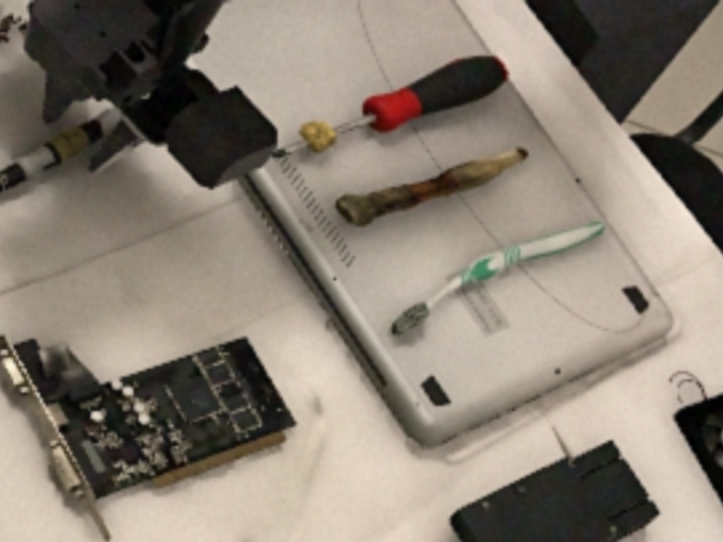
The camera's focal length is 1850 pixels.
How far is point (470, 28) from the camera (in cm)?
126.8
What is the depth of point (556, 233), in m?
1.211
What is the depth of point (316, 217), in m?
1.140
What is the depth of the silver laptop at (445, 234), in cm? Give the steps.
True span ≈ 20.3 cm
Endpoints: (377, 131), (550, 392)
Apparent span = √((550 − 377)² + (392 − 131)²) = 313 px
Distance from the camera = focal length × true span ÷ apparent span = 1850 × 20.3 ÷ 313 = 120.0 cm
